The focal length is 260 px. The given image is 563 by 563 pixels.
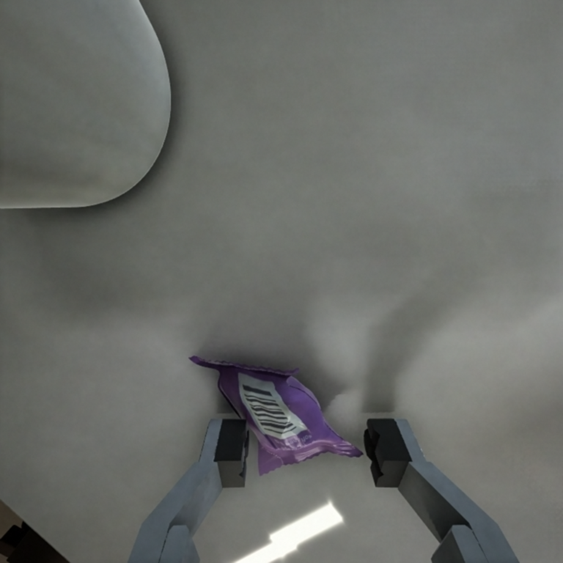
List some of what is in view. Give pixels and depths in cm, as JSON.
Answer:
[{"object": "purple wrapped candy", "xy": [278, 401], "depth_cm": 9.1}]

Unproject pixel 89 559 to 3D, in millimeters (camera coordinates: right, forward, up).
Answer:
(-98, 132, -142)

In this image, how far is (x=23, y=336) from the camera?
0.107 metres

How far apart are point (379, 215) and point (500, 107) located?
2.10 inches

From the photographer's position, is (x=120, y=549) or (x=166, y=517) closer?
(x=166, y=517)

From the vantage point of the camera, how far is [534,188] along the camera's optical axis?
95 millimetres

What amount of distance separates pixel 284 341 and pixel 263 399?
0.024 m

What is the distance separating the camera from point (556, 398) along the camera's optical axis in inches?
4.43

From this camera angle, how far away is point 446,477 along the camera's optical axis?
0.083 m

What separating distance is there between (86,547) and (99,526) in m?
0.015

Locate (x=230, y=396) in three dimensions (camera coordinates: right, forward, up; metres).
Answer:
(-0.021, 0.105, -0.047)

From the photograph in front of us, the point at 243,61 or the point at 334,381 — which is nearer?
the point at 243,61

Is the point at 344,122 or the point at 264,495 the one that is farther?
the point at 264,495

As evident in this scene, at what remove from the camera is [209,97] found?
0.292 feet

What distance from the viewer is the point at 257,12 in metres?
0.084

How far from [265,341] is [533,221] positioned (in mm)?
112

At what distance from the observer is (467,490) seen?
0.123 metres

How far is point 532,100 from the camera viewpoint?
0.089m
